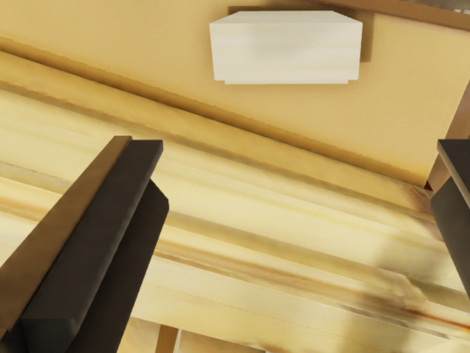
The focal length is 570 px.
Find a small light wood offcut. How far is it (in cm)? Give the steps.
Position in the image: (305, 43)
Opposite edges: (211, 47), (361, 47)
Size in the image = 361 − 211 = 150 px
Physical size ≈ 4.8 cm
Depth = focal length × physical size ÷ size in the image = 570 × 4.8 ÷ 150 = 18.2 cm
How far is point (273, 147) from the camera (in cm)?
21.1
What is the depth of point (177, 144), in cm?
19.7
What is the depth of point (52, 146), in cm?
18.6
